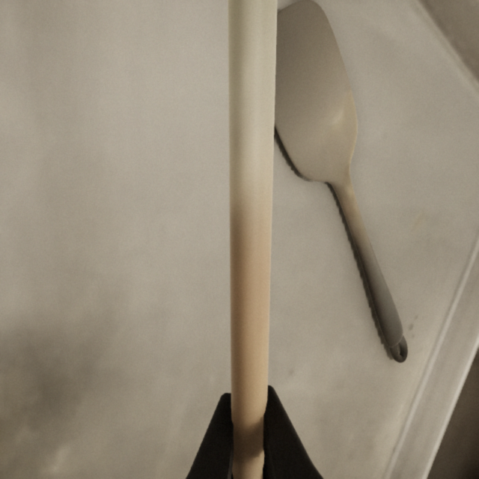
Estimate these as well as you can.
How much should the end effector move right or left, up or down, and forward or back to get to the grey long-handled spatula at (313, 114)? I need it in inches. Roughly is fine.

1 right, then 2 up, then 5 forward

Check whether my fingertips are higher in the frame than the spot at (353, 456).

yes

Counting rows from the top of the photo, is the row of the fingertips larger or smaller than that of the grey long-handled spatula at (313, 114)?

larger

